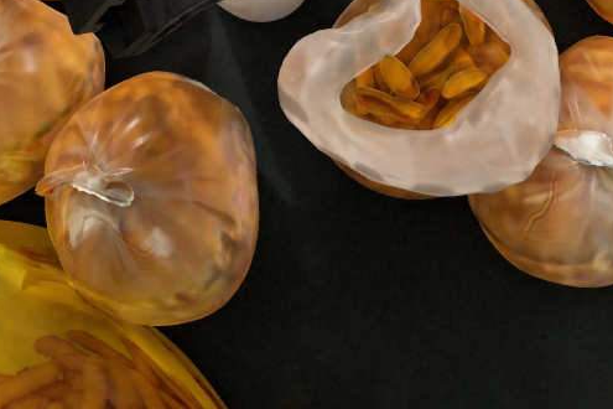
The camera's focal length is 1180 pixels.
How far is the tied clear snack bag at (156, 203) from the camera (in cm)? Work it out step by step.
True size: about 15.9 cm
Endpoints: (118, 84), (194, 320)
Apparent size = sqrt((194 - 118)^2 + (320 - 84)^2) = 248 px
Distance = focal length * true size / apparent size = 1180 * 15.9 / 248 = 75.7 cm
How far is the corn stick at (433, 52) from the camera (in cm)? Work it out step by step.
True size: about 4.3 cm
Endpoints: (412, 74), (460, 26)
Apparent size = sqrt((460 - 412)^2 + (74 - 26)^2) = 68 px
Distance = focal length * true size / apparent size = 1180 * 4.3 / 68 = 74.6 cm
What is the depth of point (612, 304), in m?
0.824
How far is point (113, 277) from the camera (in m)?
0.740
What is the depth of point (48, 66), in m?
0.761
